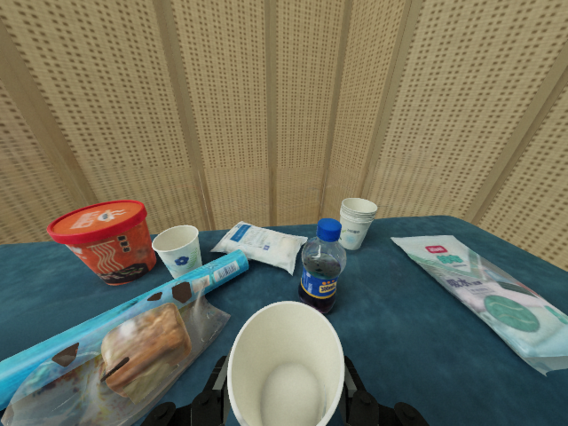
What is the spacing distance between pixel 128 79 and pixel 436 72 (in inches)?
49.92

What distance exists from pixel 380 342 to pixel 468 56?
1058mm

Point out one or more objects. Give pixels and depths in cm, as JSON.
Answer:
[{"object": "red noodle tub", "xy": [136, 258], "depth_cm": 31.1}, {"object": "cola bottle", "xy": [312, 283], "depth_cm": 24.3}, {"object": "brown bread", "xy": [128, 364], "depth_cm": 16.1}, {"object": "white paper cup", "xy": [269, 341], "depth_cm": 15.1}]

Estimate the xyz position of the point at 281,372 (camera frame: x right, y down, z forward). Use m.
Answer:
(-0.002, 0.150, 0.164)

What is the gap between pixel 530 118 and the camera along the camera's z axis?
648 millimetres

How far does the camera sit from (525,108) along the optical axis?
0.647 m

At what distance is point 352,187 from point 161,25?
122.6 centimetres

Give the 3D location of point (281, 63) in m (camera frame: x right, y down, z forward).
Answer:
(-0.013, -0.872, 1.012)

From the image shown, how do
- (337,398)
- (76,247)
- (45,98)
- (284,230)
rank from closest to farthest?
(337,398), (76,247), (284,230), (45,98)

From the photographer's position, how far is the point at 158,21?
71.0 cm

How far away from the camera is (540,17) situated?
0.566 metres

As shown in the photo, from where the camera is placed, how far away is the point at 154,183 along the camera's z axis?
0.898m

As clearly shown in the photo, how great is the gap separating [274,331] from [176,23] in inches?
46.72

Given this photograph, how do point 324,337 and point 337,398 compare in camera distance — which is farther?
point 324,337

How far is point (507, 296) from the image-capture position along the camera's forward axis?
0.918 ft

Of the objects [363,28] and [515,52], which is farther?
[363,28]

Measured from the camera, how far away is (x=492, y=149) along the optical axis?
0.727 metres

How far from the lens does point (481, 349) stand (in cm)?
23.9
